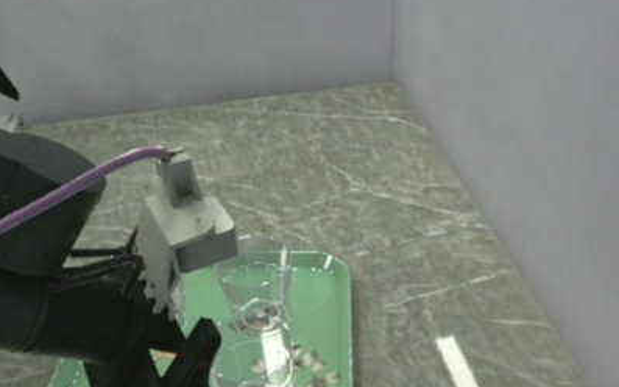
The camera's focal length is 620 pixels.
Estimate how far from the lens the spot at pixel 365,208 is. Tell me briefly.
=> Close to 87.7cm.
Estimate how far from the lens the spot at pixel 128,188 is. Tell me briefly.
=> Close to 94.7cm.
Estimate how far from the lens the spot at pixel 412,330 is. Tell me briefly.
=> Close to 68.7cm.
Estimate how far from the lens the spot at pixel 209,267 is. Tell me briefly.
=> Close to 78.0cm.
Estimate how far from the lens the spot at pixel 526,94 is. Tell me briefly.
=> Close to 68.6cm.
Estimate how far from the lens the spot at pixel 582,11 is. Tell me briefly.
=> Close to 56.5cm.
How far into the scene is the spot at pixel 52,144, counting from the camera? Answer in a sentence.
=> It's 35.9cm away.
Measure how far the spot at pixel 412,330 and the spot at pixel 526,94 are from each other. Answer in a sentence.
=> It's about 28.4cm.
